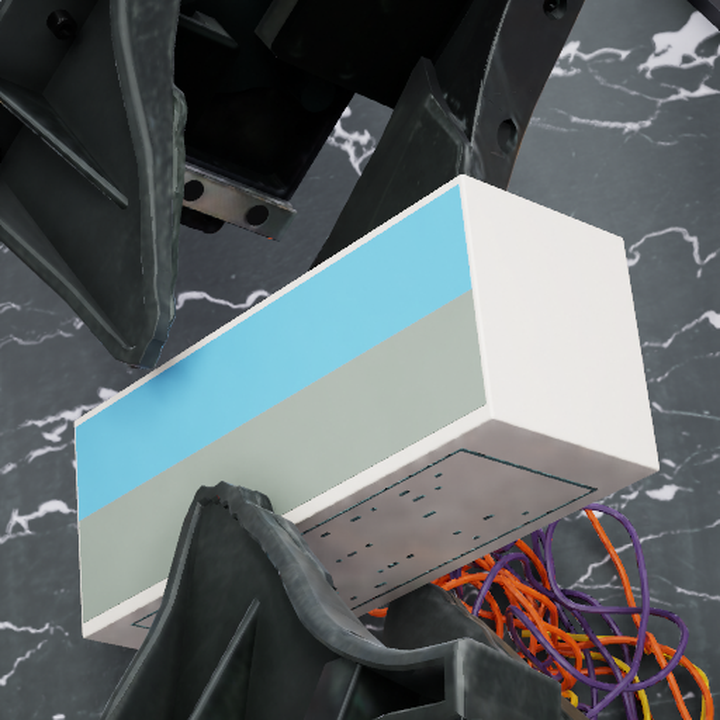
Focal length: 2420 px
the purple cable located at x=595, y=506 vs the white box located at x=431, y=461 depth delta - 24.3 centimetres
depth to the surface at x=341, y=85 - 56.5 centimetres
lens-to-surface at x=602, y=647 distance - 69.5 centimetres
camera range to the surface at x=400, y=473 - 43.8 centimetres
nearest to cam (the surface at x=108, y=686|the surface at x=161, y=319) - The surface at x=161, y=319
